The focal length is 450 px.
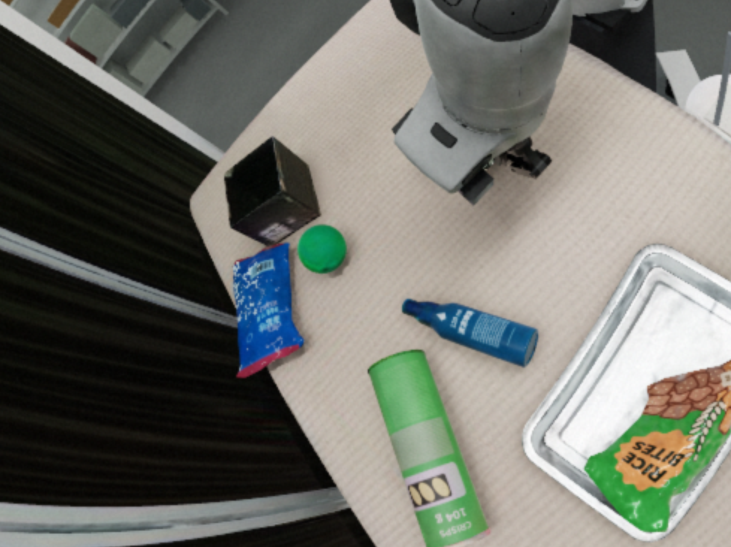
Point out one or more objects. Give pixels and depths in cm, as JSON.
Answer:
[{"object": "blue bottle", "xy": [523, 338], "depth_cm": 41.6}, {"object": "black open box", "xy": [274, 190], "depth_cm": 73.0}, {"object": "green cylindrical can", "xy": [440, 477], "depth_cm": 39.6}, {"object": "blue package", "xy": [257, 331], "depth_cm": 59.7}, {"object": "green ball", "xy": [317, 253], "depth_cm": 56.3}]

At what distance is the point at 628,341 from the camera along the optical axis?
1.289 ft

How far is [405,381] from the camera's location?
1.460 ft

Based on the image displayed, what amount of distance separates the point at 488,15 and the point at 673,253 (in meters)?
0.34

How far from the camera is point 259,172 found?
0.69 metres

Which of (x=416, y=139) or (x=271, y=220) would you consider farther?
(x=271, y=220)

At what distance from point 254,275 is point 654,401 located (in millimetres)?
525

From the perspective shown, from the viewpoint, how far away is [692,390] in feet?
1.00

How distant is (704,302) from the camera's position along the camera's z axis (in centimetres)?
35.9

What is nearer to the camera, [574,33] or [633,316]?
[633,316]

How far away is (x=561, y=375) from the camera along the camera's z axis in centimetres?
40.6

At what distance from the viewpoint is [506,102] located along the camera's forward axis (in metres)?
0.23

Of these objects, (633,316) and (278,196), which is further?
(278,196)

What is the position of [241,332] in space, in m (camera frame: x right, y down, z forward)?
(-0.179, 0.086, 0.627)

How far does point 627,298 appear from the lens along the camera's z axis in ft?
1.30

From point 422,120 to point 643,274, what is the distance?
28.1 cm

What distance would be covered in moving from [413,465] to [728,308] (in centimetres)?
35.5

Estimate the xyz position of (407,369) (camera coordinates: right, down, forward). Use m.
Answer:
(0.043, 0.099, 0.451)
